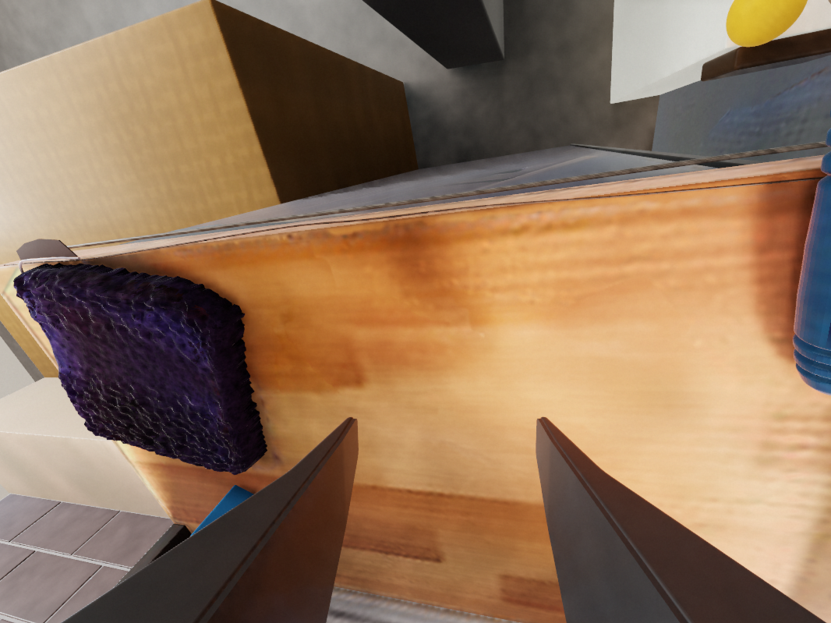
**What's the distance from the claw tips to the folded purple cloth located at (x=139, y=342)? (Unit: m) A rough figure will do.**
0.14 m

**What is the two-direction offset between the gripper axis and pixel (x=609, y=405)? (Unit: m) A rough figure will do.**
right by 0.06 m and up by 0.00 m

**Pixel (x=374, y=267), pixel (x=503, y=376): which is nearer to the fingertips?**
pixel (x=503, y=376)

**Tell me how far into the scene pixel (x=609, y=405) sits, measured from the camera. (Unit: m) A rough figure will do.**
0.12 m

